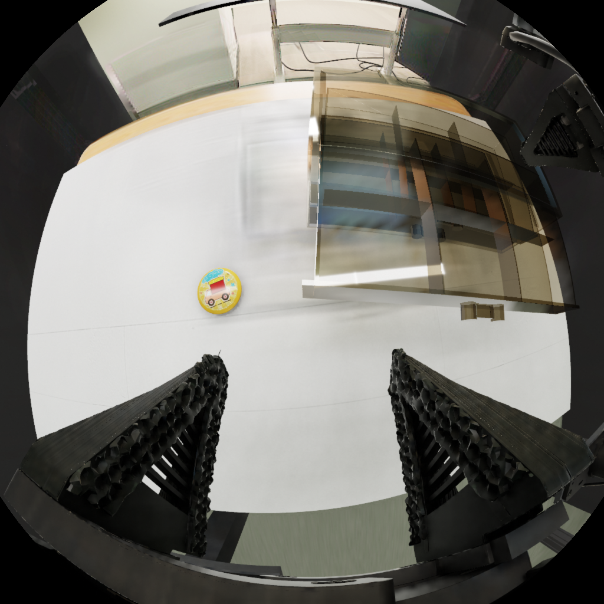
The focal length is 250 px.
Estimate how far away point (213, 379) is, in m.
0.085
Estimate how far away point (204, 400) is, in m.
0.076
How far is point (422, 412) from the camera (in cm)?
6.2
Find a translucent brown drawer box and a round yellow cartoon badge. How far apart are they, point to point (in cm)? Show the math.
Translucent brown drawer box: pixel (408, 172), depth ≈ 16.1 cm
Round yellow cartoon badge: pixel (213, 292), depth ≈ 20.8 cm
Gap across the image ≈ 18.4 cm
Depth gap = 20.8 - 16.1 = 4.7 cm
Total distance = sqrt(gap across the image^2 + depth gap^2) = sqrt(18.4^2 + 4.7^2) = 19.0 cm
